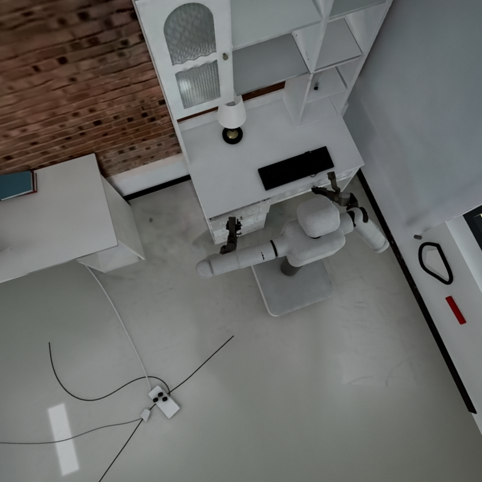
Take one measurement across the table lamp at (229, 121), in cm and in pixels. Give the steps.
Real size ≈ 14.8 cm
Edges: (220, 124), (246, 117)
Size in the image = √((246 − 220)² + (124 − 117)²) = 27 px
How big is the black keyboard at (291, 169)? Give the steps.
Real size ≈ 44.6 cm
Edges: (261, 181), (330, 156)
Size in the image = √((330 − 261)² + (181 − 156)²) = 73 px
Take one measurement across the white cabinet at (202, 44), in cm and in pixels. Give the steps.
Real size ≈ 30.0 cm
Edges: (154, 60), (231, 35)
Size in the image = √((231 − 154)² + (60 − 35)²) = 81 px
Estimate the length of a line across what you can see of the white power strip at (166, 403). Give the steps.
Real size ≈ 22.5 cm
Edges: (153, 389), (175, 413)
Size in the image = √((175 − 153)² + (413 − 389)²) = 33 px
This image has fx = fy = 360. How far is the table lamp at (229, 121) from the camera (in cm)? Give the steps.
Depth = focal length × real size / size in the image = 360 × 14.8 / 27 = 197.3 cm
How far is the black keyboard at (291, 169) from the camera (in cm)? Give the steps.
Depth = focal length × real size / size in the image = 360 × 44.6 / 73 = 219.9 cm
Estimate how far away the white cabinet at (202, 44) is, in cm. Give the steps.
Depth = focal length × real size / size in the image = 360 × 30.0 / 81 = 133.3 cm
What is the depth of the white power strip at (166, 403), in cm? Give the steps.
Depth = focal length × real size / size in the image = 360 × 22.5 / 33 = 245.5 cm
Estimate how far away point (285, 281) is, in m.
2.545
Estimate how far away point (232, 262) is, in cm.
166.6
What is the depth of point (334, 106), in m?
2.297
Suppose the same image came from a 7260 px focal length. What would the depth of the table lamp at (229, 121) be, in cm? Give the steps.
Depth = focal length × real size / size in the image = 7260 × 14.8 / 27 = 3979.6 cm
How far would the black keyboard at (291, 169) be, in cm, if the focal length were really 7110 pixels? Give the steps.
Depth = focal length × real size / size in the image = 7110 × 44.6 / 73 = 4343.9 cm
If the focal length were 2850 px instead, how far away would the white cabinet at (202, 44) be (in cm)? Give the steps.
Depth = focal length × real size / size in the image = 2850 × 30.0 / 81 = 1055.6 cm
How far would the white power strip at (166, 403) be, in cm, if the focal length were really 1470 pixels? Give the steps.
Depth = focal length × real size / size in the image = 1470 × 22.5 / 33 = 1002.3 cm
